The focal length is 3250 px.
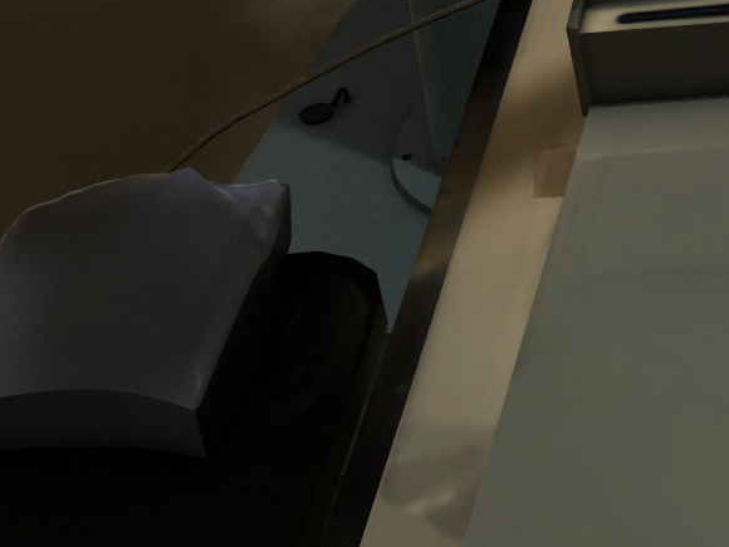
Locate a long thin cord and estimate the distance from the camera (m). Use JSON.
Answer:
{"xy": [292, 86], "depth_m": 1.919}

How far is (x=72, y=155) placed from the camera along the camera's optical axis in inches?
130.03

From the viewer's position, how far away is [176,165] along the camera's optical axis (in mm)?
1904

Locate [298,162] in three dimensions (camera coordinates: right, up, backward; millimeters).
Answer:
(-52, 87, -2546)

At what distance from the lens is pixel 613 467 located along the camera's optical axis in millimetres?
1468

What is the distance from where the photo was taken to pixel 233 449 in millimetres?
1606

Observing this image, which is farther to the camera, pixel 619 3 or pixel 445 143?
pixel 445 143

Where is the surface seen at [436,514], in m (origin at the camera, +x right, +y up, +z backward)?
(0.034, -0.115, -1.548)

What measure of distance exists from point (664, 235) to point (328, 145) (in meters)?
0.969

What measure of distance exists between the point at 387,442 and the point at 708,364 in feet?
0.580

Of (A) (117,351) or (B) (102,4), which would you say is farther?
(B) (102,4)

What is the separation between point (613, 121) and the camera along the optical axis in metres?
1.705

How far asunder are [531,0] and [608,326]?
0.419 m

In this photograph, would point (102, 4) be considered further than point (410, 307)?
Yes

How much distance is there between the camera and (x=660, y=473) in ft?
4.784

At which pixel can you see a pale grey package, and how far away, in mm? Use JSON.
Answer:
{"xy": [142, 272], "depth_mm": 1641}

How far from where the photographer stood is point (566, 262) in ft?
5.277

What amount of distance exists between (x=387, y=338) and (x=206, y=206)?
2.235 ft

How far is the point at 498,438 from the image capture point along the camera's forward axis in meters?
1.503
